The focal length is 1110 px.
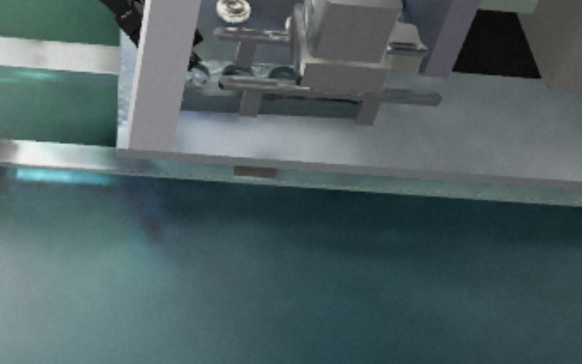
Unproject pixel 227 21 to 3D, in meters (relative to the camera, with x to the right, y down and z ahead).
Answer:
(-0.065, -0.166, 1.142)

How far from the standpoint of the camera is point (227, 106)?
1046 mm

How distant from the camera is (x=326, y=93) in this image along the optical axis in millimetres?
994

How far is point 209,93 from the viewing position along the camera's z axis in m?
1.033

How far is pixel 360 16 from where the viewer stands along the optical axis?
0.930m

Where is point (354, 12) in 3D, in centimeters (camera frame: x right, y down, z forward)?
(5.3, -14.1, 92.7)

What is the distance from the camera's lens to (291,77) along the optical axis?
3.552 ft

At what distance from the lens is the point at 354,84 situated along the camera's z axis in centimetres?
98.2

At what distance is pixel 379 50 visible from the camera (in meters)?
0.962

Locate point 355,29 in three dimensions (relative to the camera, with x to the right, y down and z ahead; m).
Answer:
(0.055, -0.128, 0.941)

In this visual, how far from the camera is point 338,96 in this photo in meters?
0.998

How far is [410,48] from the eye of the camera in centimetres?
105.9
